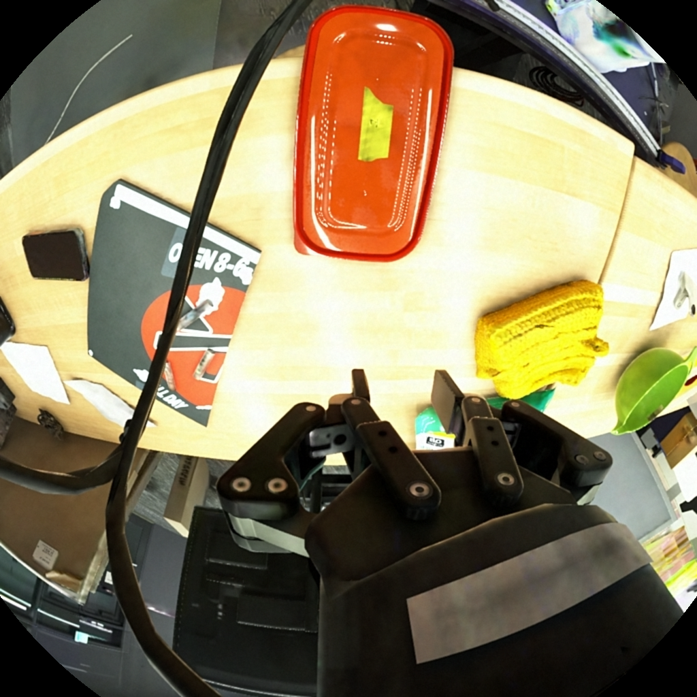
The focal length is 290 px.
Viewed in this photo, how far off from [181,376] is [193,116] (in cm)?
32.4

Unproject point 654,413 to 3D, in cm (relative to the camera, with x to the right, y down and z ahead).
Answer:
(64.8, 13.8, 37.0)

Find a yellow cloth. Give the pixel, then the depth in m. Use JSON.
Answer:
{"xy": [559, 331], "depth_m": 0.280}

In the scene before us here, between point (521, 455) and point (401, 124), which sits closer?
point (521, 455)

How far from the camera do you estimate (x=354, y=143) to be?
196 mm

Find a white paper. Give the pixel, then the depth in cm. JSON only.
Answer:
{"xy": [122, 412], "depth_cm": 42.1}

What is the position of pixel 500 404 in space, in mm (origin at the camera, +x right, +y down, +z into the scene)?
(225, 83, 392)

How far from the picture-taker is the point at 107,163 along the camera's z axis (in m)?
0.185

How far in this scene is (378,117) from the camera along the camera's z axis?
18.1cm

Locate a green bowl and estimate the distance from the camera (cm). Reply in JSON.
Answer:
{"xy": [666, 376], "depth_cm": 35.2}

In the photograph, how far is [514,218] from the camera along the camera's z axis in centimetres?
24.5

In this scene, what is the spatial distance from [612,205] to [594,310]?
0.133 m

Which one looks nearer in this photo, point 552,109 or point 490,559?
point 490,559

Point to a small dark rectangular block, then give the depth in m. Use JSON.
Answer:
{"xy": [66, 254], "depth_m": 0.227}

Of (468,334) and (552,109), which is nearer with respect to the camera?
(552,109)

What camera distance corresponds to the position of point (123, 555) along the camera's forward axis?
0.136 feet

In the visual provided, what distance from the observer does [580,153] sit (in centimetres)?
18.9

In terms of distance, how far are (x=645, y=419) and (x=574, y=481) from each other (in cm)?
64.1

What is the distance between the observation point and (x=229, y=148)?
99 mm

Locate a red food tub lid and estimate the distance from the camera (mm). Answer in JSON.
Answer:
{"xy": [355, 201], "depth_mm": 228}

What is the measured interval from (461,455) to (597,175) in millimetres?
344

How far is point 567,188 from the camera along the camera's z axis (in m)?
0.216
